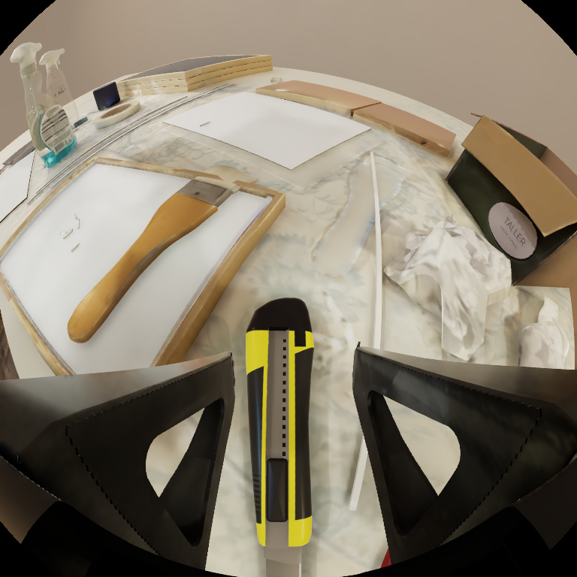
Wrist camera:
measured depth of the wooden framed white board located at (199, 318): 0.145 metres
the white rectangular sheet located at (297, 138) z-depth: 0.288 metres
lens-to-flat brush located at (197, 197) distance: 0.196 metres
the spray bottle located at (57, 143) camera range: 0.283 metres
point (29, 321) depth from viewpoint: 0.131 metres
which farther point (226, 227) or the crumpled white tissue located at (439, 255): point (226, 227)
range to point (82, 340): 0.128 metres
